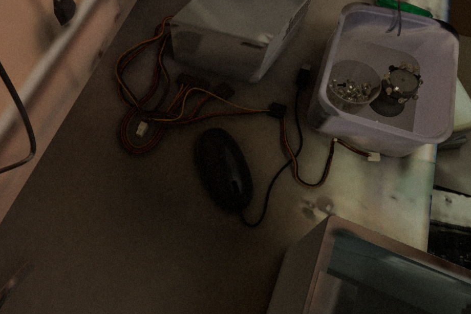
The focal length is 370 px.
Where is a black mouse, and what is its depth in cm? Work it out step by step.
Position in the image: (212, 157)
Edge pixels: (208, 129), (241, 209)
Apparent size = sqrt((241 - 208)^2 + (209 - 129)^2) = 87 px
True size: about 10.2 cm
Distance = focal length * true size / apparent size = 370 * 10.2 / 87 = 43.4 cm
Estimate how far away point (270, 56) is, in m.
0.483
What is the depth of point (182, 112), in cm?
46.6
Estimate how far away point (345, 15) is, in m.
0.478
